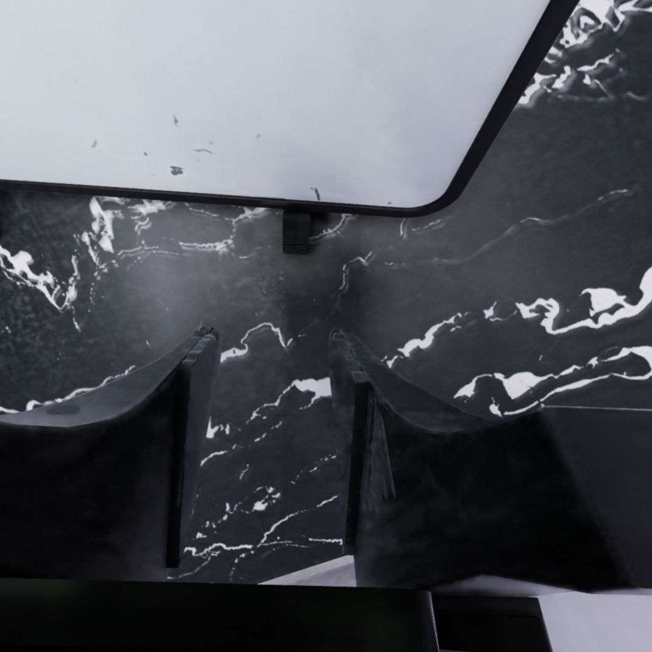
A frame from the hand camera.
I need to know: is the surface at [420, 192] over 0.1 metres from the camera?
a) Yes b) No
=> a
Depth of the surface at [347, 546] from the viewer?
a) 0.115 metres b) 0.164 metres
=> a
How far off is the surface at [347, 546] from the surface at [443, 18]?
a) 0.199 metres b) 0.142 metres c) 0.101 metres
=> b
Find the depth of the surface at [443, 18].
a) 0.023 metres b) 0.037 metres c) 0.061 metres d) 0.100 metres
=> d
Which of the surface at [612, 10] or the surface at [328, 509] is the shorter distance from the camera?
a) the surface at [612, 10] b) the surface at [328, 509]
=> a
